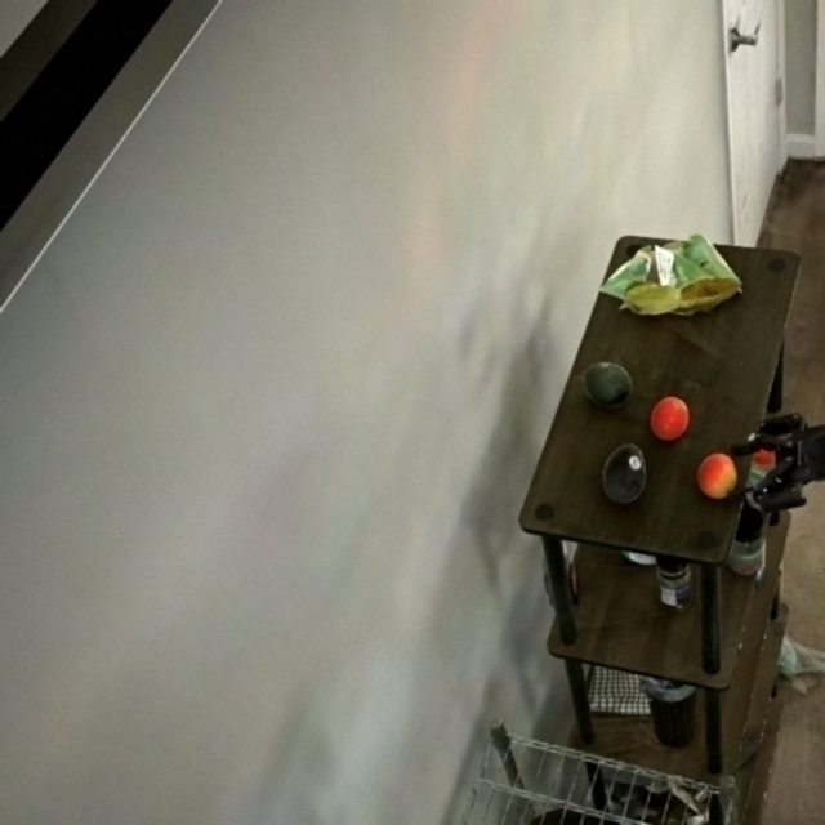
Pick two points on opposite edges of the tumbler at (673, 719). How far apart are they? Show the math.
Real size: about 7.4 cm
Endpoints: (653, 723), (695, 716)
Size in pixels = sqrt((695 - 653)^2 + (723 - 716)^2) = 43 px
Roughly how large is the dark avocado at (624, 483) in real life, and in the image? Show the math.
Real size: about 8.5 cm
Endpoints: (624, 445), (624, 504)
Size in pixels = 504 - 445 = 59 px
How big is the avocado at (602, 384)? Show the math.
Real size: about 6.8 cm
Endpoints: (584, 384), (631, 384)
Size in pixels = 631 - 584 = 47 px
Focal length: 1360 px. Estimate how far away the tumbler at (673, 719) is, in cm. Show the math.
Depth = focal length * real size / size in pixels = 1360 * 7.4 / 43 = 234.0 cm
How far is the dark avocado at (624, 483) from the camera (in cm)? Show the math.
Depth = focal length * real size / size in pixels = 1360 * 8.5 / 59 = 195.9 cm
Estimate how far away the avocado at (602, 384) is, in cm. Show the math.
Depth = focal length * real size / size in pixels = 1360 * 6.8 / 47 = 196.8 cm
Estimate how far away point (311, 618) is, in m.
1.617
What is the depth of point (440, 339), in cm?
188.0
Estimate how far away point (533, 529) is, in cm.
191.1
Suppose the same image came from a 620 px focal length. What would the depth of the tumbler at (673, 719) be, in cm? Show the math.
Depth = focal length * real size / size in pixels = 620 * 7.4 / 43 = 106.7 cm
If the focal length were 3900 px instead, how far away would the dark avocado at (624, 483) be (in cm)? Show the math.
Depth = focal length * real size / size in pixels = 3900 * 8.5 / 59 = 561.9 cm
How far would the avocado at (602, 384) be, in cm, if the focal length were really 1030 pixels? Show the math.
Depth = focal length * real size / size in pixels = 1030 * 6.8 / 47 = 149.0 cm
